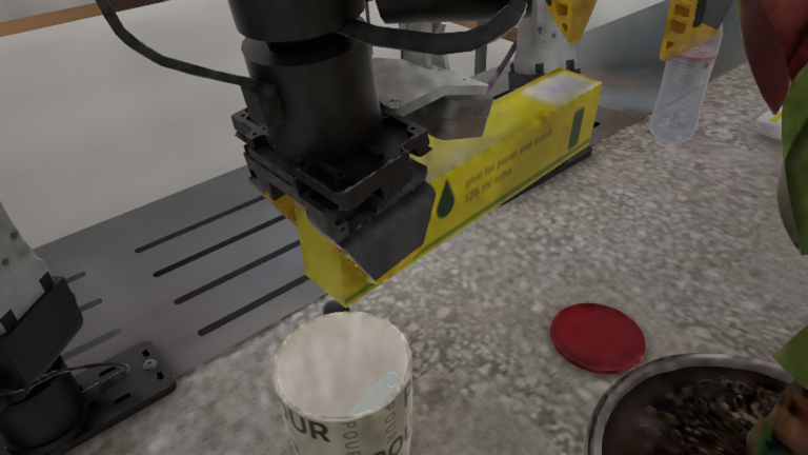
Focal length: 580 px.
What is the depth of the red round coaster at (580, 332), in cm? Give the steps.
True size ≈ 8.8 cm
Opposite edges: (550, 338), (644, 338)
Size in the image = 644 − 550 = 94 px
Depth = focal length × true size ÷ size in the image = 580 × 8.8 ÷ 94 = 54.3 cm
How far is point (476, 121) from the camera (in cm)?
33.1
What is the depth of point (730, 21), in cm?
127.7
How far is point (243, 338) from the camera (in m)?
0.58
